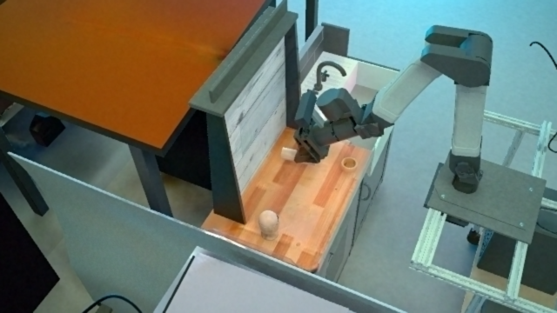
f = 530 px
> How far is point (72, 139) from me, looking through this camera?
[A] 386 centimetres [B] 1190 centimetres [C] 220 centimetres [D] 678 centimetres
C
> Does point (517, 302) lie beyond 40 centimetres of the camera?
[A] Yes [B] No
A
> Checking: how far is point (332, 95) from my camera right now?
[A] 28 centimetres [B] 236 centimetres [C] 116 centimetres [D] 57 centimetres
C
> What distance is there between point (257, 135) and point (517, 302)?
[A] 38 centimetres [B] 67 centimetres [C] 22 centimetres [D] 13 centimetres
B
> From the camera's viewpoint, is point (257, 135) closer in than point (387, 170)?
[A] Yes [B] No
A
> Distance of point (332, 95) relative to point (432, 61)?
[A] 25 centimetres [B] 14 centimetres [C] 45 centimetres
A
> Which would the camera see as farther away: point (432, 61) or point (53, 154)?
[A] point (53, 154) [B] point (432, 61)
A
